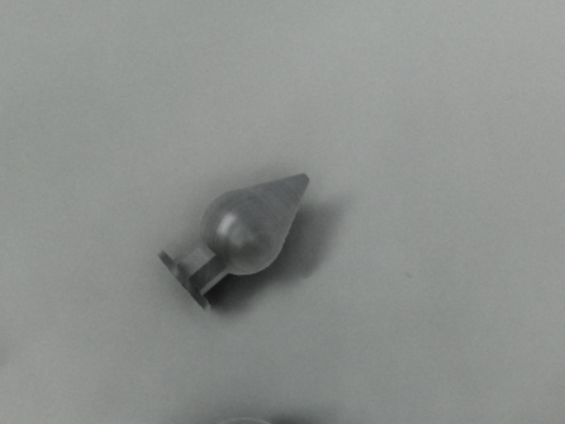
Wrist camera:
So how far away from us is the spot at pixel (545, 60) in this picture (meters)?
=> Seen from the camera, the spot at pixel (545, 60) lies at a depth of 0.243 m.
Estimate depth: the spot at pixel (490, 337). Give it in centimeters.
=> Along the camera's viewing axis, the spot at pixel (490, 337) is 16.4 cm out.
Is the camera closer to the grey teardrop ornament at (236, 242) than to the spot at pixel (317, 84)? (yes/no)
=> yes
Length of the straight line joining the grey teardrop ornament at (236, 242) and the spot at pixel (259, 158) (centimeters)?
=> The distance of the grey teardrop ornament at (236, 242) from the spot at pixel (259, 158) is about 6.5 cm.
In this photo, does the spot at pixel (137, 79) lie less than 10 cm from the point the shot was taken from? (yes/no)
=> no
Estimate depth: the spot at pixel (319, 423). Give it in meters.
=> The spot at pixel (319, 423) is at a depth of 0.142 m.
